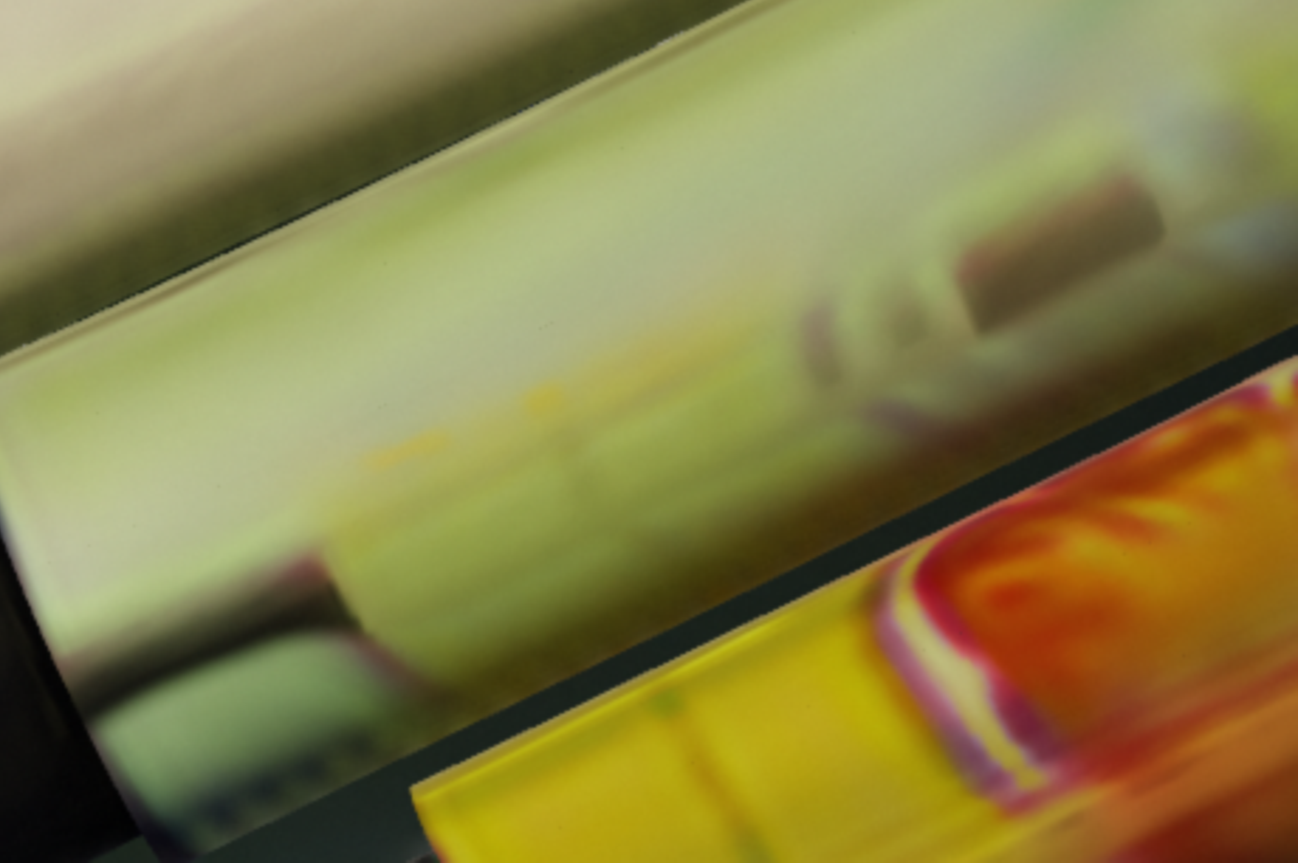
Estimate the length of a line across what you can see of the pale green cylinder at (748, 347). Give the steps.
Real span: about 4.9 cm
Endpoints: (611, 67), (844, 544)
Span in pixels = sqrt((844 - 611)^2 + (544 - 67)^2) = 531 px
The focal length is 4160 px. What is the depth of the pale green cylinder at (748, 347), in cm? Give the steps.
Distance = focal length * real span / span in pixels = 4160 * 4.9 / 531 = 38.4 cm
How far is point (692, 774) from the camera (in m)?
0.355
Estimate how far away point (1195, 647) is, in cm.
35.2
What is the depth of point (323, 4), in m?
0.391
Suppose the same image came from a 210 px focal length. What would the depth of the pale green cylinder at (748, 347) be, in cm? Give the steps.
Distance = focal length * real span / span in pixels = 210 * 4.9 / 531 = 1.9 cm
